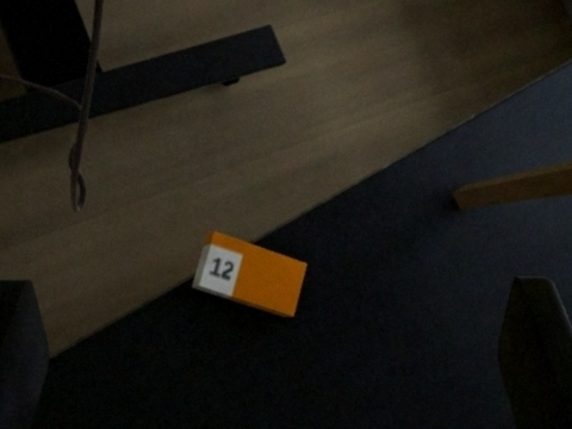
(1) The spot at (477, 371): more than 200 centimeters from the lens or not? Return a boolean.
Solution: false
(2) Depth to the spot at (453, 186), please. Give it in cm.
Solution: approximately 86.6 centimeters
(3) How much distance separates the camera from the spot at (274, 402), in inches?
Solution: approximately 29.7 inches
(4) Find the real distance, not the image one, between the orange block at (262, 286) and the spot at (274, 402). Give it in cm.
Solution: approximately 11.0 centimeters
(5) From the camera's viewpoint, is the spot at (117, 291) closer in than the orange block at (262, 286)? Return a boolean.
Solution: false
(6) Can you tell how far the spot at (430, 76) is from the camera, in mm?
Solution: approximately 1378 millimeters
